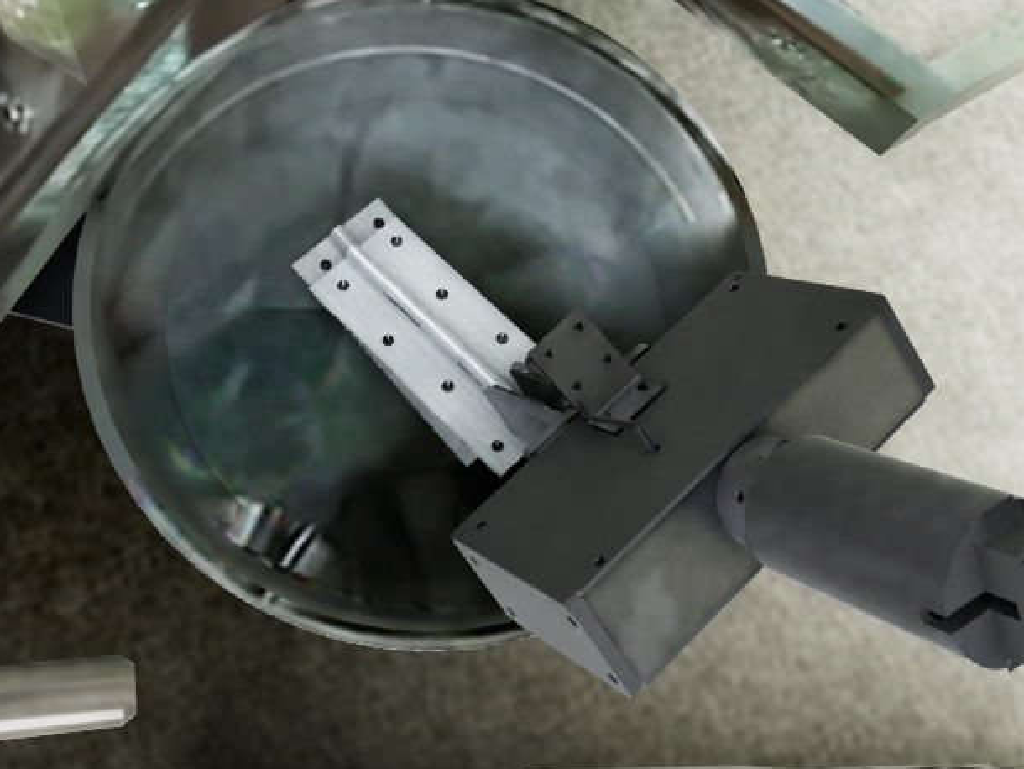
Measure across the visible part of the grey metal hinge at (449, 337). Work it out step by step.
True span ≈ 5.6 cm
Edges: (404, 383), (486, 300)
Span in the image = sqrt((486 - 404)^2 + (383 - 300)^2) = 117 px
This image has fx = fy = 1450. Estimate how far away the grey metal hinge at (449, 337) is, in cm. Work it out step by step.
Depth = focal length * true span / span in the image = 1450 * 5.6 / 117 = 69.4 cm
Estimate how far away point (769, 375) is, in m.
0.496
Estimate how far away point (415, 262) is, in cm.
68.5
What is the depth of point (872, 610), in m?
0.411
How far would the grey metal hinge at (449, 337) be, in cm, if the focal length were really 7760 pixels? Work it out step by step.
Depth = focal length * true span / span in the image = 7760 * 5.6 / 117 = 371.4 cm
